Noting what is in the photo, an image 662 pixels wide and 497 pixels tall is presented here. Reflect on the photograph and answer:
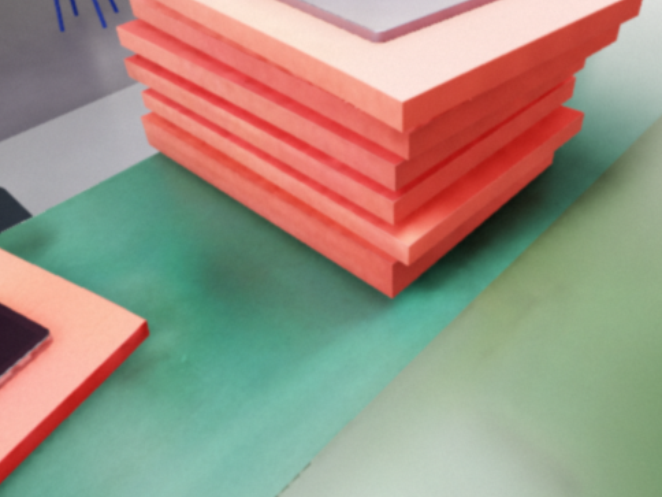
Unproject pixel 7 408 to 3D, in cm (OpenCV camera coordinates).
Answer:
(-23.7, 11.7, 43.7)

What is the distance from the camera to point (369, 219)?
48.8cm

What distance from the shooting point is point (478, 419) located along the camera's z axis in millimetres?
430

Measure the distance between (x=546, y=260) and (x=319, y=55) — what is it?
0.282m

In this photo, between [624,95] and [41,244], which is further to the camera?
[624,95]

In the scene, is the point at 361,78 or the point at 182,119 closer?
the point at 361,78

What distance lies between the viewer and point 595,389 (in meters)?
0.441

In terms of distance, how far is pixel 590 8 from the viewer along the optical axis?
0.452 meters

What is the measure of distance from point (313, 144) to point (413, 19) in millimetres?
127

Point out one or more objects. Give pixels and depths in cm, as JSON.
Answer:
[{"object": "foam board", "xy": [416, 66], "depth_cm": 39.8}]

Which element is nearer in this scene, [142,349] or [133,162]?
[142,349]

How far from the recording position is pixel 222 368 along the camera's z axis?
0.477 metres

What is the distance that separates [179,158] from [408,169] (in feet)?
1.159

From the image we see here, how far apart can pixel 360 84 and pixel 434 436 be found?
249mm

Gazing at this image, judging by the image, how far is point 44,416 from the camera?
0.429 meters

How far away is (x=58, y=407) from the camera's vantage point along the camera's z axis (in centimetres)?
43.6

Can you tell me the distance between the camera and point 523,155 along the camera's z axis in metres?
0.541

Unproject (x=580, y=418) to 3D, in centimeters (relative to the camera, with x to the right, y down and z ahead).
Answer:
(17.6, 11.9, 42.5)
